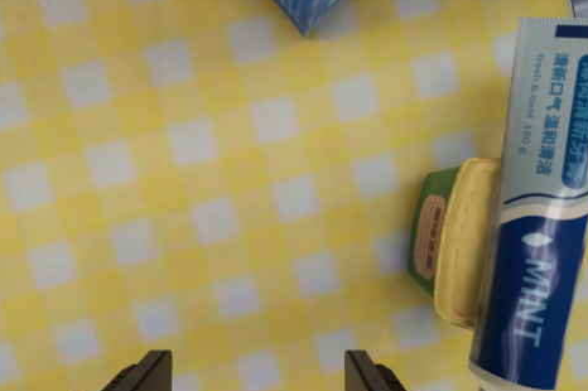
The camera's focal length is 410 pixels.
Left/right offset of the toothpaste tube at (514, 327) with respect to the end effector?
Best guess: 0.110 m right.
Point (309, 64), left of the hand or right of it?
Right for point (309, 64).
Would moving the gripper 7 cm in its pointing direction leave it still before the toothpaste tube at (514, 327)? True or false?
False
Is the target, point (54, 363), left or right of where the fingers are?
Left for point (54, 363).
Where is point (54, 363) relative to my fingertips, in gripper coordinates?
Go 0.140 m left, 0.042 m down and 0.126 m forward.
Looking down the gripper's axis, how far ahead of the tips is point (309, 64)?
Looks like 0.111 m.
